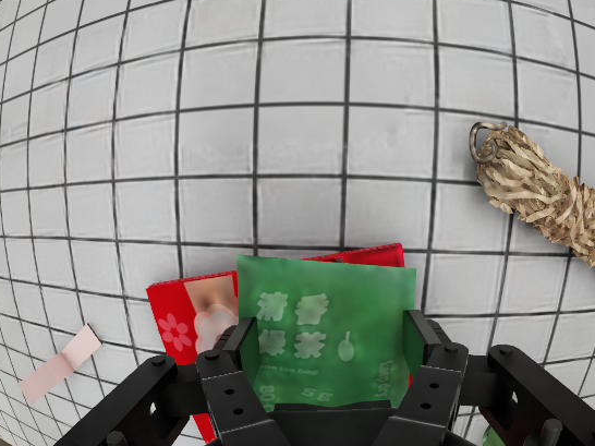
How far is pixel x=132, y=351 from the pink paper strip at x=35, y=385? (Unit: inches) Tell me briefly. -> ~3.7in
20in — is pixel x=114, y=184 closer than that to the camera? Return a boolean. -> true
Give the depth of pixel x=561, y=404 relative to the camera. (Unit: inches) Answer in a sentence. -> It's 2.3in away.
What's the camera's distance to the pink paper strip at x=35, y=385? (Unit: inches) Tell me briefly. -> 7.2in, roughly.
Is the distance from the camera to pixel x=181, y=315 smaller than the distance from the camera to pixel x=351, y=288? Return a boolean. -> false
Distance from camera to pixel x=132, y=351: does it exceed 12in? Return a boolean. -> false
